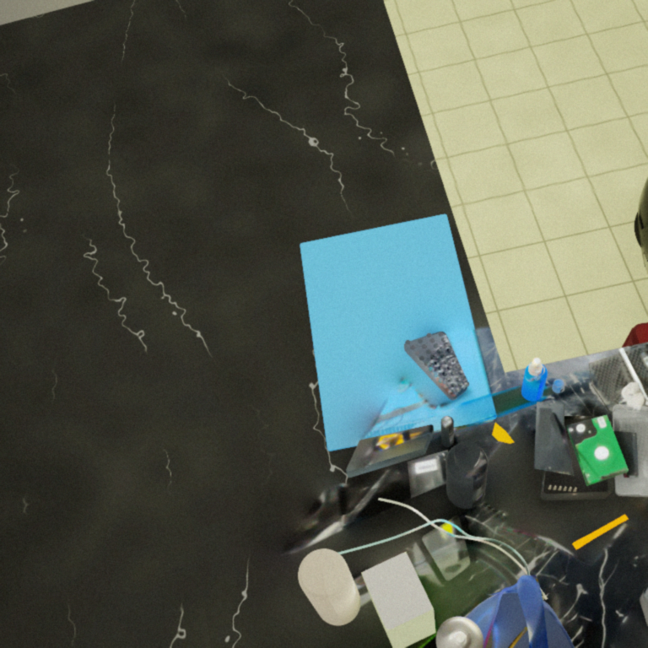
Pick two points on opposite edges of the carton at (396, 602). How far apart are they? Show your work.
Physical span ≈ 7.2 cm
Edge pixels: (377, 612), (425, 590)
Span in pixels = √((425 - 377)² + (612 - 590)²) = 53 px
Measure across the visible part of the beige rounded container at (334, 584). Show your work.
Physical span ≈ 6.9 cm
Edge pixels: (308, 598), (351, 576)
Span in pixels = √((351 - 308)² + (598 - 576)²) = 48 px
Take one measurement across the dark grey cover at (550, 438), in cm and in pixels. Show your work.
Physical span ≈ 5.1 cm
Edge pixels: (534, 438), (566, 438)
Span in pixels = 566 - 534 = 32 px
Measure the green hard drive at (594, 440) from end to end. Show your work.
Physical span ≈ 10.3 cm
Edge pixels: (587, 419), (608, 479)
Span in pixels = √((608 - 587)² + (479 - 419)²) = 64 px
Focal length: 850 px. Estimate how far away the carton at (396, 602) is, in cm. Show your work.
Depth = focal length × physical span / span in pixels = 850 × 7.2 / 53 = 115.5 cm
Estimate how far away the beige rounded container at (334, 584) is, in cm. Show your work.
Depth = focal length × physical span / span in pixels = 850 × 6.9 / 48 = 122.2 cm
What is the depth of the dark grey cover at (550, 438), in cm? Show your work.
Depth = focal length × physical span / span in pixels = 850 × 5.1 / 32 = 135.5 cm
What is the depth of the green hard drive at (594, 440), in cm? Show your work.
Depth = focal length × physical span / span in pixels = 850 × 10.3 / 64 = 136.8 cm
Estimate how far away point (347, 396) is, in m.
1.54
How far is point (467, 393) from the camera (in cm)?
150.8
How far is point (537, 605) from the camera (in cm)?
117.8
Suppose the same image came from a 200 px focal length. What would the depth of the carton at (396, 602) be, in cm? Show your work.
Depth = focal length × physical span / span in pixels = 200 × 7.2 / 53 = 27.2 cm
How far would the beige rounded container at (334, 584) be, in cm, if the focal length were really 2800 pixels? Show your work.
Depth = focal length × physical span / span in pixels = 2800 × 6.9 / 48 = 402.5 cm
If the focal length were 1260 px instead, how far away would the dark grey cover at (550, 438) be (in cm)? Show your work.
Depth = focal length × physical span / span in pixels = 1260 × 5.1 / 32 = 200.8 cm
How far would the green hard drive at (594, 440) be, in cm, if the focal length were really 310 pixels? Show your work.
Depth = focal length × physical span / span in pixels = 310 × 10.3 / 64 = 49.9 cm
